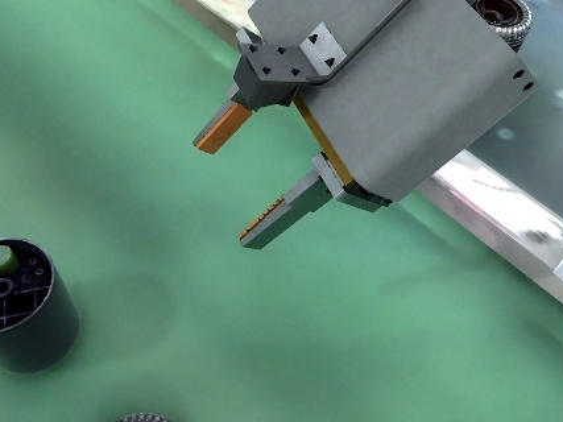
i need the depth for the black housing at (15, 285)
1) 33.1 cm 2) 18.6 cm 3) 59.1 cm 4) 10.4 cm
1)
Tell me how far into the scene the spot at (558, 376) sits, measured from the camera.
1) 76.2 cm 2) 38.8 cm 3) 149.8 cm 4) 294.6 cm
2)
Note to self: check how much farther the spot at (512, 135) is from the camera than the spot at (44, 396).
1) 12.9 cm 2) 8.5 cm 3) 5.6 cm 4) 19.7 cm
1)
